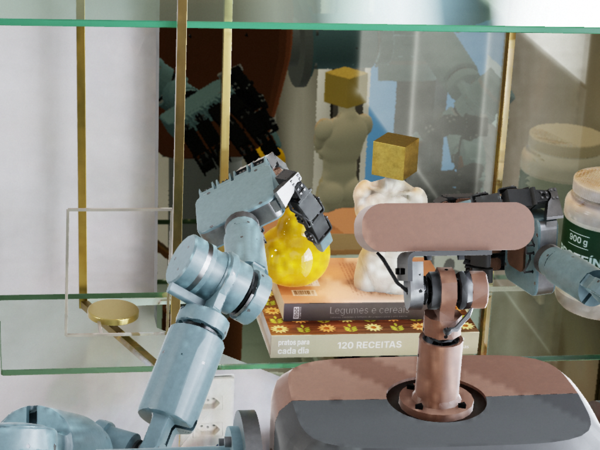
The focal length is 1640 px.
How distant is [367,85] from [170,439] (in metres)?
0.661

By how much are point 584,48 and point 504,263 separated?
0.317m

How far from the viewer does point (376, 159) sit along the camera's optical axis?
2.097 metres

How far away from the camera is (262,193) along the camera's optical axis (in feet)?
6.598

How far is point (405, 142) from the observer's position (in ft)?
6.863

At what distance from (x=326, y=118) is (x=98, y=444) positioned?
73.7 centimetres

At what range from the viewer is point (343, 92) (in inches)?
87.72

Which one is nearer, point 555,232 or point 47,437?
point 47,437

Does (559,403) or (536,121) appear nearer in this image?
(559,403)

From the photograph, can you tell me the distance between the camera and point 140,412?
177.5 cm

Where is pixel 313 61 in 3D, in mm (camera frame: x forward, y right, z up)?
(2204, 18, 220)

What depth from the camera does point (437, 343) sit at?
1494mm

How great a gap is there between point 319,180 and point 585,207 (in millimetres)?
363

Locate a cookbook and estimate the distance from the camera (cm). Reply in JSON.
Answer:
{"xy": [282, 332], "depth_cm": 208.7}

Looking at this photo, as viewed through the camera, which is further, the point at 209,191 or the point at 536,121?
the point at 536,121

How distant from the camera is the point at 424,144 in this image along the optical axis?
2.277 m

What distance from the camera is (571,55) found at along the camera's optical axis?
89.33 inches

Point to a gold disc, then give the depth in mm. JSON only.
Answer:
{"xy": [114, 316], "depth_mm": 2155}

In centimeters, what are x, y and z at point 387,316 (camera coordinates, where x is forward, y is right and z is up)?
(214.0, 11.3, -11.9)
